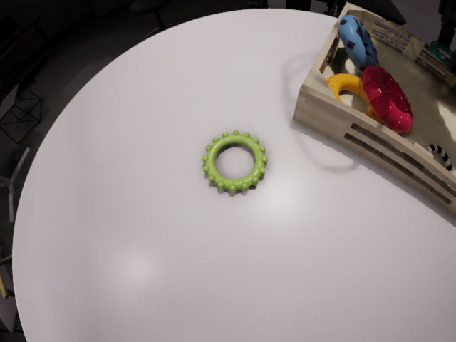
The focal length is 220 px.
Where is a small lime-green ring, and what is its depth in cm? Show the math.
Position in the image: (250, 143)
Edge pixels: (205, 165), (266, 157)
Apparent span = √((266 - 205)² + (165 - 157)²) = 62 px
Real span ≈ 6.2 cm
Depth = focal length · real span / apparent span = 220 · 6.2 / 62 = 22.0 cm
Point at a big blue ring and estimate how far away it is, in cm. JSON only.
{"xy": [352, 39], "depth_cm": 20.1}
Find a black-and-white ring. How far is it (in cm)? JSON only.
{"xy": [443, 155], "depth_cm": 18.9}
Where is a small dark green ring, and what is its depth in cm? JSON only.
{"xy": [434, 44], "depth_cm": 15.7}
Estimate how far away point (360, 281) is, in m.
0.168
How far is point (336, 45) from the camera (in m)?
0.233
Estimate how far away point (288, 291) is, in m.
0.176
